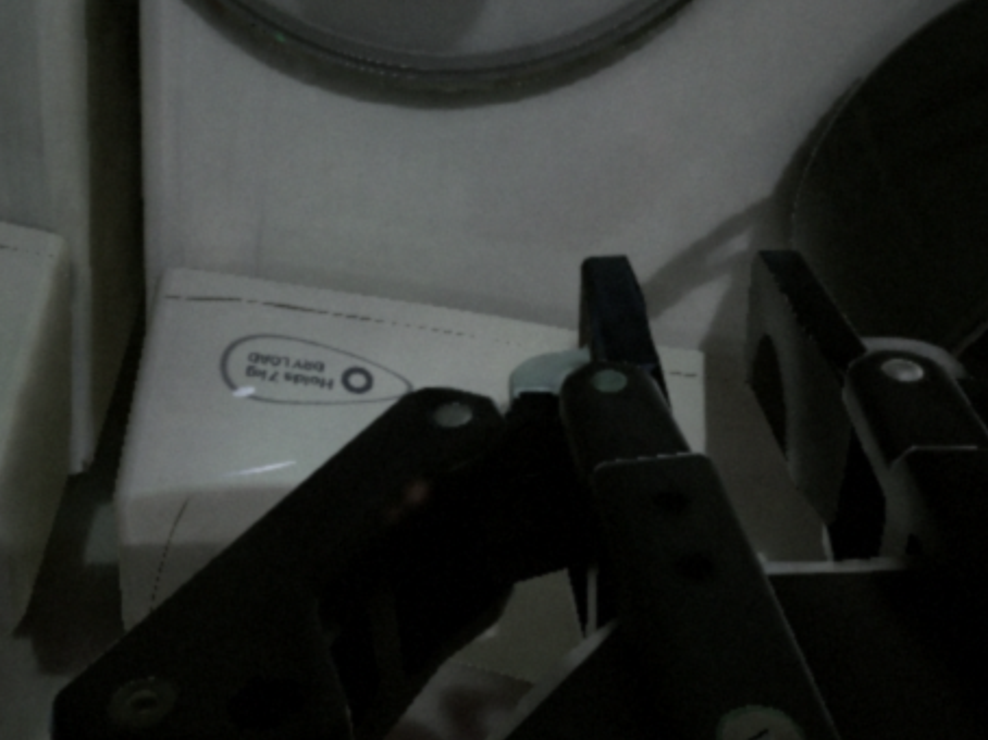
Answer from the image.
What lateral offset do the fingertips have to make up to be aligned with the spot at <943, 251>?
78 mm right
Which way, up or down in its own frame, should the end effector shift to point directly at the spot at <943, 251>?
down
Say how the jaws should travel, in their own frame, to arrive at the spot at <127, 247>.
192 mm left, 106 mm down, 292 mm forward
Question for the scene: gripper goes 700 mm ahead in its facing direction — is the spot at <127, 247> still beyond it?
no
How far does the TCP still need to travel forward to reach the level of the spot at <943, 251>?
roughly 91 mm
